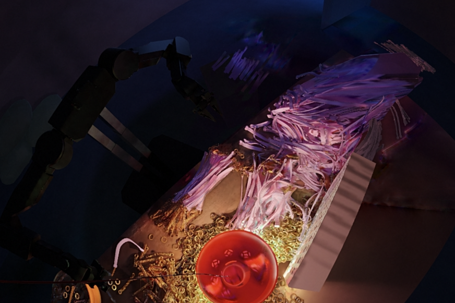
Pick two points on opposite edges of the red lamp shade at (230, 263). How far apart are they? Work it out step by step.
True size ~ 26.8 cm
Endpoints: (208, 241), (266, 299)
Size in the image = sqrt((266 - 208)**2 + (299 - 241)**2) = 82 px
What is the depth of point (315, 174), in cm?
101.8
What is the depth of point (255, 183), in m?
1.034
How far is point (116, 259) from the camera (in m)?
1.021
